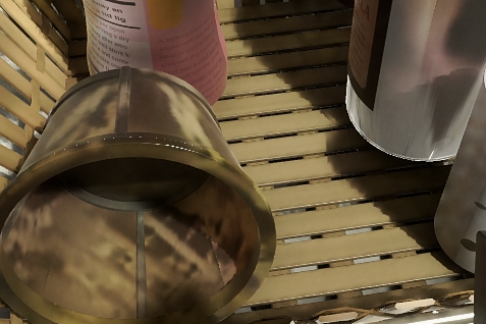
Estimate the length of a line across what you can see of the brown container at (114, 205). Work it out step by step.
Physical span ≈ 8.5 cm
Opposite edges: (30, 153), (254, 292)
Apparent span = √((254 − 30)² + (292 − 153)²) = 264 px
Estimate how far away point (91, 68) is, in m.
0.30
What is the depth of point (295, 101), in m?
0.32
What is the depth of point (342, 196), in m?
0.29
